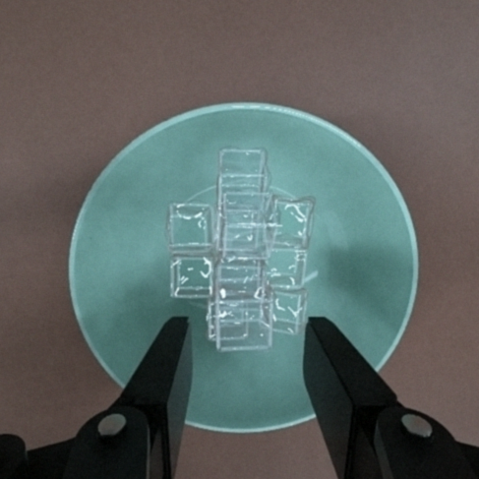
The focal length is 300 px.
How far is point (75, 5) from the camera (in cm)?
14.5
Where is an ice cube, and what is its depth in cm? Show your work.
Location: (239, 212)
Edges: (249, 260), (251, 192)
Apparent span = √((251 − 249)² + (260 − 192)²) = 68 px
Actual span ≈ 2.8 cm
Depth = focal length × actual span ÷ apparent span = 300 × 2.8 ÷ 68 = 12.4 cm
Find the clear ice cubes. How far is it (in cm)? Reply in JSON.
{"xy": [254, 313], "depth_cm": 10.4}
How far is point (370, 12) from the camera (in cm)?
14.6
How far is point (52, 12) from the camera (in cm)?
14.6
